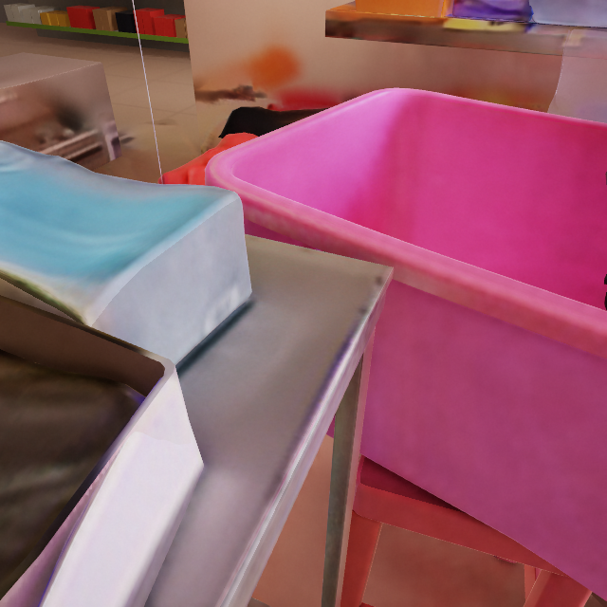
* **more remote of the point at (397, 66) and the white box near (112, 571):** the point at (397, 66)
* **farther one between the point at (518, 385) and the point at (110, 233):** the point at (518, 385)
* **the point at (374, 491)/the point at (251, 201) farther from lens:** the point at (374, 491)
